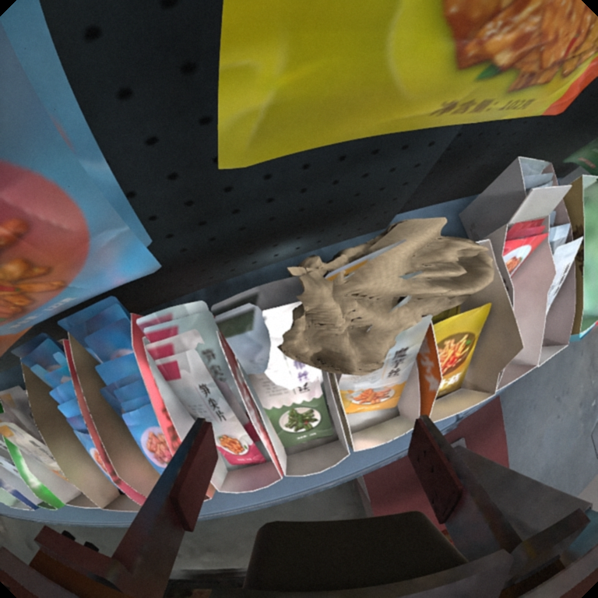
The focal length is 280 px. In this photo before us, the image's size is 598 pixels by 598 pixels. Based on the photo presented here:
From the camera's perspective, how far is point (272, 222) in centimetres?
22.3

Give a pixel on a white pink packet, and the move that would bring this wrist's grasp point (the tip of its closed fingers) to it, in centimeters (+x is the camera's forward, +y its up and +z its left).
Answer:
(185, 367), offset (10.8, 0.4, 10.0)

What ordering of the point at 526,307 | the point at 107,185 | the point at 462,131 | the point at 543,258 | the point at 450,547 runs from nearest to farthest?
the point at 450,547 → the point at 107,185 → the point at 462,131 → the point at 543,258 → the point at 526,307

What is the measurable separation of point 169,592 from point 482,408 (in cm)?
156.3

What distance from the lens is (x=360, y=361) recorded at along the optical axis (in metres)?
0.164

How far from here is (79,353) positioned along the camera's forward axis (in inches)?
8.02

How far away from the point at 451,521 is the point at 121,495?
1.289ft

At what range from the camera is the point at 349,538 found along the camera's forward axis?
0.96 inches

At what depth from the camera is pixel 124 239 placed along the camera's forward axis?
0.083 metres

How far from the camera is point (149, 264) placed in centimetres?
11.5

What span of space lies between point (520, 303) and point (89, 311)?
44.2 cm

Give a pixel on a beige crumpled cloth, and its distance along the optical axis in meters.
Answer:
(376, 290), 0.172 meters

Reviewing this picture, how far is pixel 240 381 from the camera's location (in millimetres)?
225

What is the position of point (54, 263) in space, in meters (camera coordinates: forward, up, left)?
(0.067, 0.011, 0.079)

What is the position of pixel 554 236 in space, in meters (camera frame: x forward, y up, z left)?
(0.228, 0.073, -0.296)

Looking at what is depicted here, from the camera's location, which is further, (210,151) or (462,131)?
(462,131)

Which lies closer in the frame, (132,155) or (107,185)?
(107,185)

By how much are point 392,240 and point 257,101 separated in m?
0.162

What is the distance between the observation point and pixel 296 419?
264 mm
